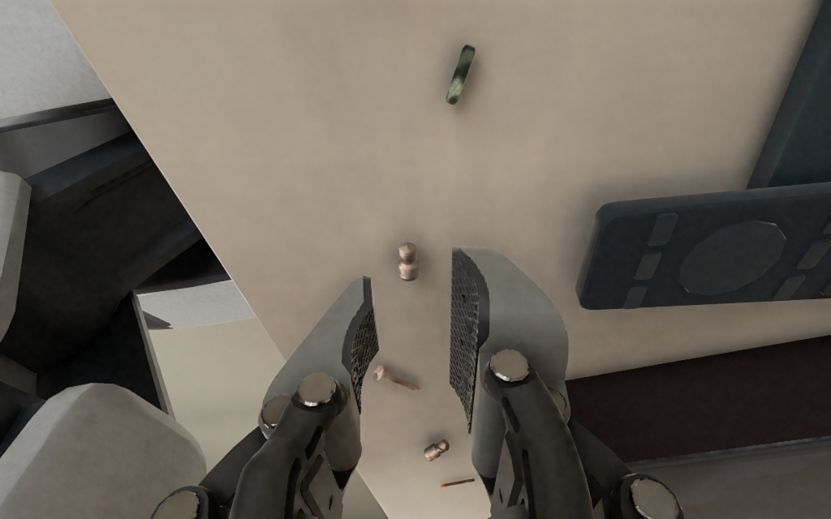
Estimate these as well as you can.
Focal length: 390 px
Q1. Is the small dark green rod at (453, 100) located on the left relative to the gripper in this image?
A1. no

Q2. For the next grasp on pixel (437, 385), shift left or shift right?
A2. right

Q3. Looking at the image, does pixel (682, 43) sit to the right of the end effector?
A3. yes

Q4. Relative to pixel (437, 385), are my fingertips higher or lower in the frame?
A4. higher

